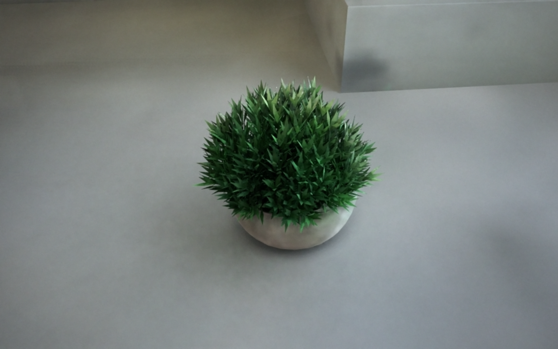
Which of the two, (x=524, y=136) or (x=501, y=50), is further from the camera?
(x=501, y=50)

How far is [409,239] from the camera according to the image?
0.429m

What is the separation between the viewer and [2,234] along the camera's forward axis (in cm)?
43.3

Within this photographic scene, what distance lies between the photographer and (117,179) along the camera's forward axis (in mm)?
491

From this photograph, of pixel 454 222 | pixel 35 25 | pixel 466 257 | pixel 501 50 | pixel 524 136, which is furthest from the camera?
pixel 35 25

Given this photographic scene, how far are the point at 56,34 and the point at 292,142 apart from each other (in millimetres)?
525

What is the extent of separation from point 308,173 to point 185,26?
50.6cm

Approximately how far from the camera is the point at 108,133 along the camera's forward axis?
55.1 centimetres

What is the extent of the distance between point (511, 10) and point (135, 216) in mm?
451

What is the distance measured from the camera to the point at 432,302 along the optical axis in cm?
37.9

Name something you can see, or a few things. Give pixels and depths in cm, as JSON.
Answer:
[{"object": "green plant", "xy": [269, 183], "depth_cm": 33.9}]

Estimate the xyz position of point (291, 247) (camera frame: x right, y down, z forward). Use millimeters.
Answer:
(10, 56, 406)

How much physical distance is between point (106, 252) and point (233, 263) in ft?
0.331

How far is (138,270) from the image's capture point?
0.402 m

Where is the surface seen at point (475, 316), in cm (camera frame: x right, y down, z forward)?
(13.7, 9.9, 37.0)

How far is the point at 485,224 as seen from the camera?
44.3 cm

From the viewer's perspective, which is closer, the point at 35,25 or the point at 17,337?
the point at 17,337

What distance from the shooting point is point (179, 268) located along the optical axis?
404 millimetres
